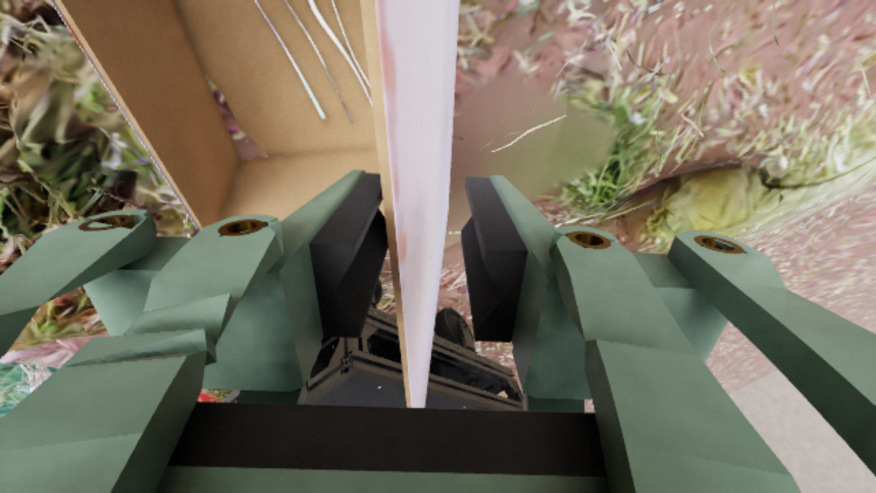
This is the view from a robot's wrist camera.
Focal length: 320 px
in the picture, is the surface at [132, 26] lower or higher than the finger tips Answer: Higher.
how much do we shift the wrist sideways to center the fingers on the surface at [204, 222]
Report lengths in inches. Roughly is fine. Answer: Left by 12 inches.
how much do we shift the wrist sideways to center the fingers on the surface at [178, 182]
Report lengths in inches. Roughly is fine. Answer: Left by 12 inches.
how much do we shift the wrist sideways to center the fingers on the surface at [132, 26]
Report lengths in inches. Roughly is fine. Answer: Left by 12 inches.
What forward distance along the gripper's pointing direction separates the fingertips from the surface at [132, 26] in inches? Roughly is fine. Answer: Approx. 12 inches.
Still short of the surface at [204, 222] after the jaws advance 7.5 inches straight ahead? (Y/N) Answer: Y.
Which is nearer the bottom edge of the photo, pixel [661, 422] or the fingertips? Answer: Pixel [661, 422].
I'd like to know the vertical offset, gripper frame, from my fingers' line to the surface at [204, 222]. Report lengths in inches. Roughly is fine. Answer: Down by 5 inches.
